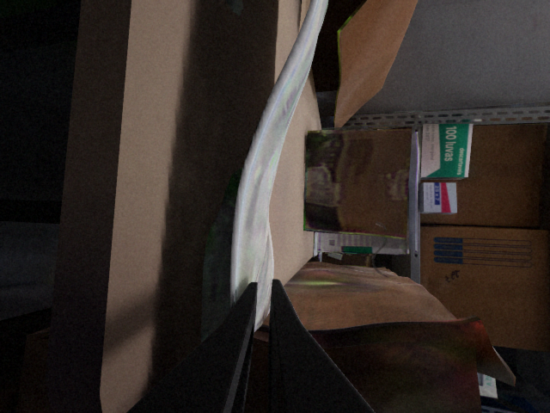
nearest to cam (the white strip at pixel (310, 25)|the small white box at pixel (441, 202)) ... The white strip
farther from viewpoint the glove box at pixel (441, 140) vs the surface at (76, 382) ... The glove box at pixel (441, 140)
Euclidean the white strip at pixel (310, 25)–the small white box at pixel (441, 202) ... 33.6 in
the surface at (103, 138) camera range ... 3.0 in
